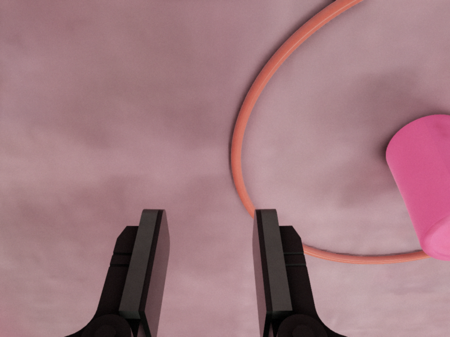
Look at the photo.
- the orange ring at (265, 73) horizontal side vs hand: right
- point (383, 256) offset from gripper (L/R): right: 8.6 cm
- TCP lateral offset to point (397, 159): right: 6.9 cm
- gripper approach distance the orange ring at (265, 73): 3.8 cm
- camera range to point (442, 130): 13.9 cm
- point (442, 130) lateral offset from jaws: right: 8.2 cm
